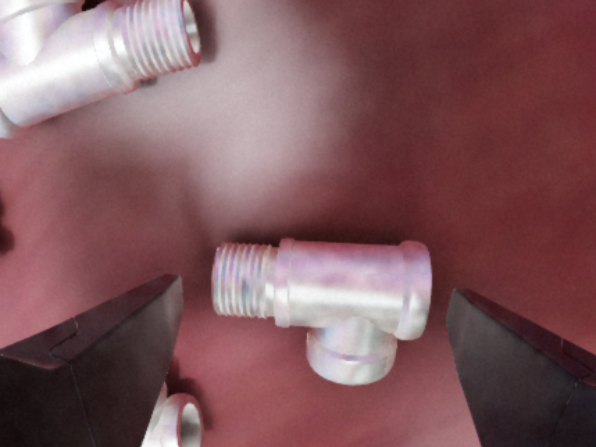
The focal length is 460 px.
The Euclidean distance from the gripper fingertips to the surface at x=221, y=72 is 2.5 in.
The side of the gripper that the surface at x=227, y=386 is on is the left.
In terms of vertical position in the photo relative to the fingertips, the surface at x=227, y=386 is further down.
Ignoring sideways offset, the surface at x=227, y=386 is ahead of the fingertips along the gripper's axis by 0.8 in.
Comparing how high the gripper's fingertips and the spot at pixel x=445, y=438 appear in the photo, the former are higher.
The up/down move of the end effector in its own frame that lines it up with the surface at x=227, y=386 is 1.7 in down.
